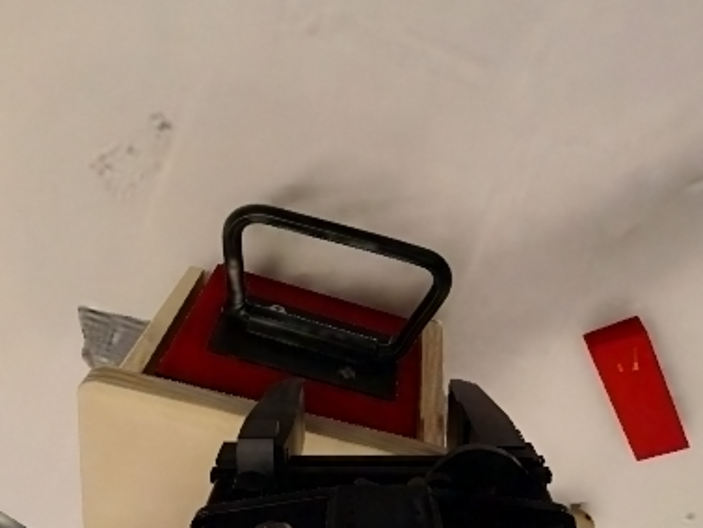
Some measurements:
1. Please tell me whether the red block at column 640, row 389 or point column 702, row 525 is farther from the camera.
point column 702, row 525
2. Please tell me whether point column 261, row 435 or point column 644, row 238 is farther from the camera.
point column 644, row 238
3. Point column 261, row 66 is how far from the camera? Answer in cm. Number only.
25.3
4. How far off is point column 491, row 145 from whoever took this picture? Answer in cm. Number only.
26.0
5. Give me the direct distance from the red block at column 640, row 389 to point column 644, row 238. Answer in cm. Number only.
8.4
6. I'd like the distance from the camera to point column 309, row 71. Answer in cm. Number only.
25.2
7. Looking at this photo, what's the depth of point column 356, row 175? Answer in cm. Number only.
27.3
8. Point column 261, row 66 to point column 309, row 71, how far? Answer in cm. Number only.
2.1
